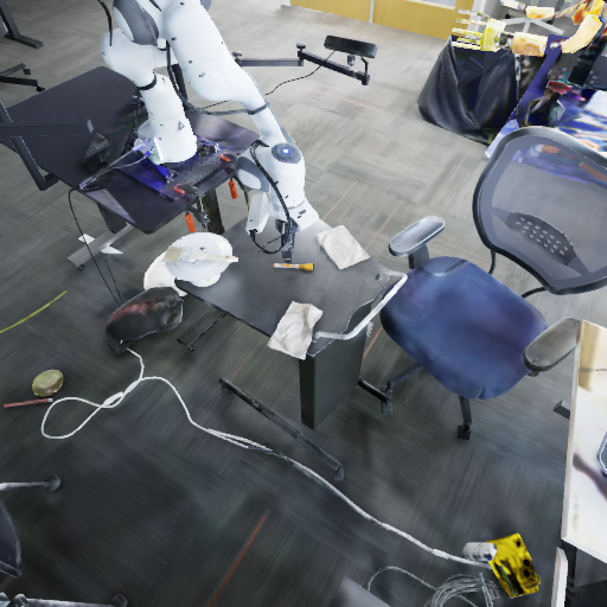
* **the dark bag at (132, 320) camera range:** 1.99 metres
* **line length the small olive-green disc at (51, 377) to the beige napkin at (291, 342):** 1.29 metres
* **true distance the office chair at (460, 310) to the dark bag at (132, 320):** 1.36 metres
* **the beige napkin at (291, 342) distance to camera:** 1.18 metres
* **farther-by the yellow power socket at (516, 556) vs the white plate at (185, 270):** 0.22 metres
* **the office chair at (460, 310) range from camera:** 1.54 metres
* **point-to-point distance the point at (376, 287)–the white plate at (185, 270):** 0.54 metres
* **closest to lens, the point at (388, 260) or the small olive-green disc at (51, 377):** the small olive-green disc at (51, 377)
